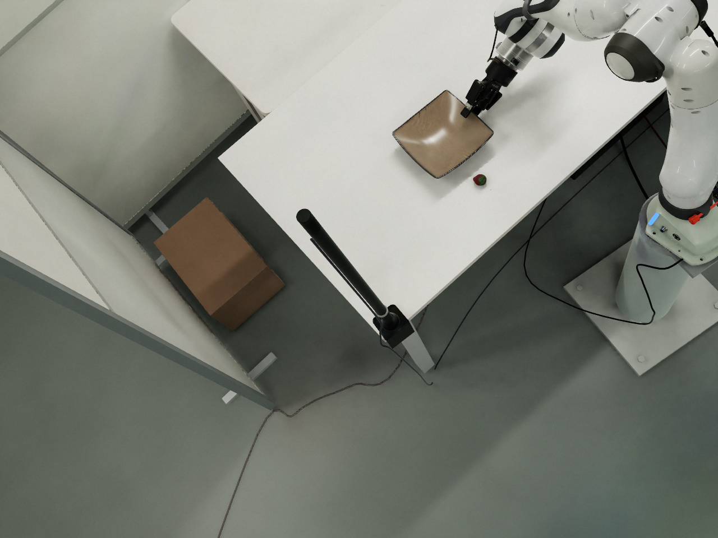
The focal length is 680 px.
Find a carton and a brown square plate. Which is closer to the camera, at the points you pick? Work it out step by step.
Carton: at (215, 276), depth ≈ 256.9 cm
Brown square plate: at (447, 147), depth ≈ 190.1 cm
Comparison: 190.1 < 256.9
Answer: brown square plate
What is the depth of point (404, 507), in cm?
233.8
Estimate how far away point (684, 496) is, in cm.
216.2
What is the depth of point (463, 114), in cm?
186.5
